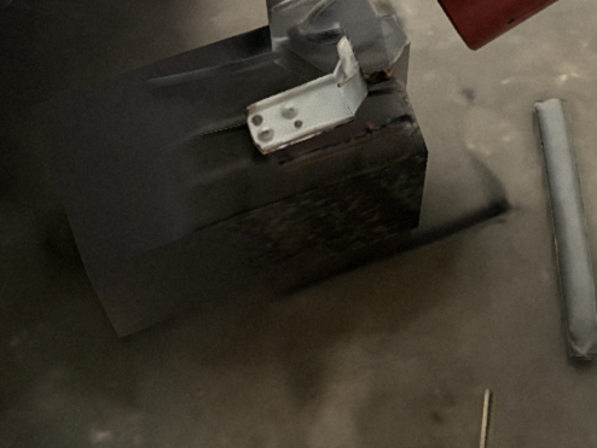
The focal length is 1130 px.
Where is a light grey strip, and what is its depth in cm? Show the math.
Location: (574, 240)
Opposite edges: (553, 231), (585, 226)
Apparent size = √((585 − 553)² + (231 − 226)²) = 32 px
Actual size ≈ 2.3 cm
Depth = focal length × actual size / apparent size = 1130 × 2.3 / 32 = 81.2 cm
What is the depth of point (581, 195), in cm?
82.4
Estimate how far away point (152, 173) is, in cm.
69.9
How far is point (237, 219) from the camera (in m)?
0.687
